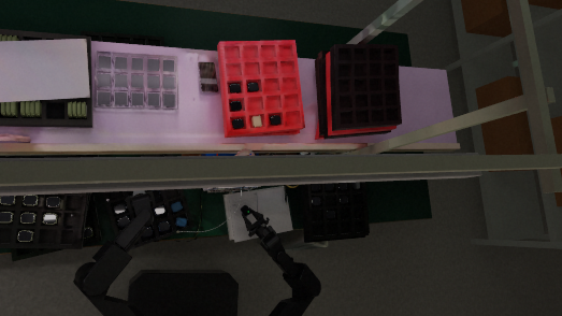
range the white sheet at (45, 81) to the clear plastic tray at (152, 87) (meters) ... 0.36
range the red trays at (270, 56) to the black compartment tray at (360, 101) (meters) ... 0.42
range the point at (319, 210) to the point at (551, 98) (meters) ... 1.03
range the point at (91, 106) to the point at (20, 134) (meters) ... 0.25
